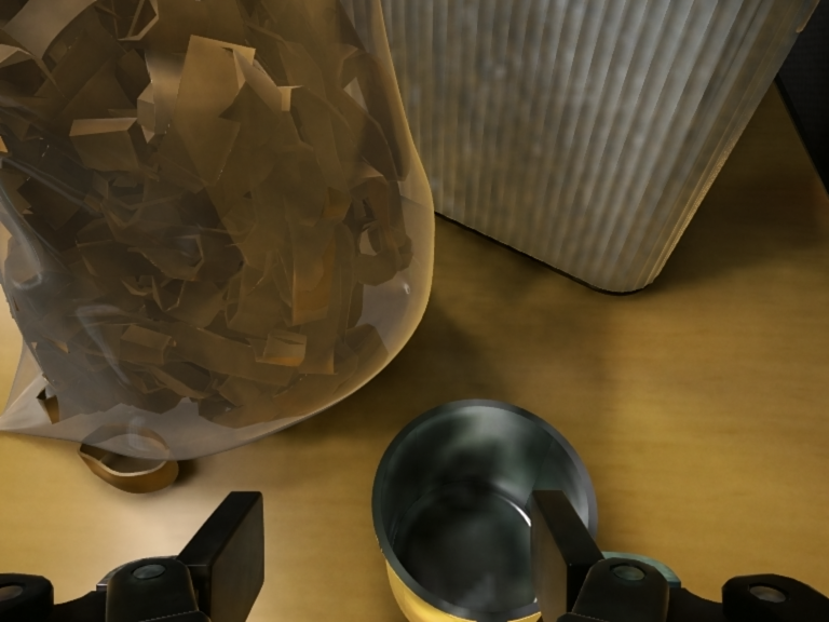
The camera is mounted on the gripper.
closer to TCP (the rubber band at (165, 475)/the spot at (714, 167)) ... The rubber band at (165, 475).
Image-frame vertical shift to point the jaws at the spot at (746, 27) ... Up.
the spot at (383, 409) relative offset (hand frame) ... Left 8 mm / up 0 mm / forward 117 mm.
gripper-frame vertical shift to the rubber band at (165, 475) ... Down 18 mm.
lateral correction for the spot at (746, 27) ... Right 100 mm.
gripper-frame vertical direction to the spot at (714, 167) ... Up.
